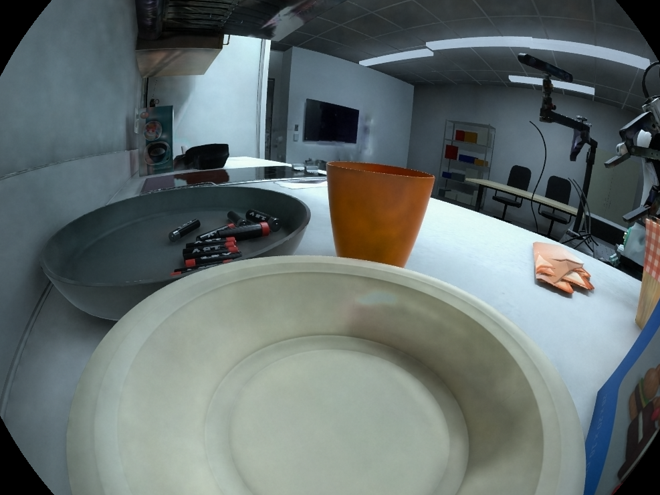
Tell me the distance from the viewpoint to the battery at (237, 231). Measure in inches.
Answer: 8.6
Could you estimate how far the peach cloth at (560, 261) is from the camera, in inches?
Answer: 8.5
If I'm looking through this camera, how far away is the orange cup at (359, 201), in inches?
Answer: 5.9
Say the depth of point (91, 400). Measure in inches.
Answer: 1.4
Find the distance between point (79, 184) and the camera. Measure in inches.
Answer: 8.5
